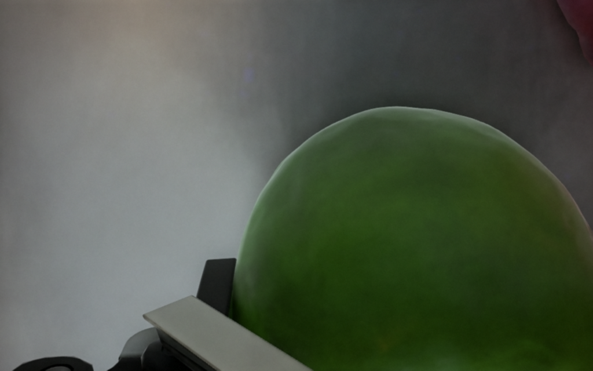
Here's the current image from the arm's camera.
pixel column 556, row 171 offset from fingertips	right by 4.6 cm / up by 1.9 cm / forward by 2.3 cm
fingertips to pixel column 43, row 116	10.1 cm
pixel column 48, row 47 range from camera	17.1 cm
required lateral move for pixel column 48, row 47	left
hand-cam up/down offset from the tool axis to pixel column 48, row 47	up by 5.4 cm
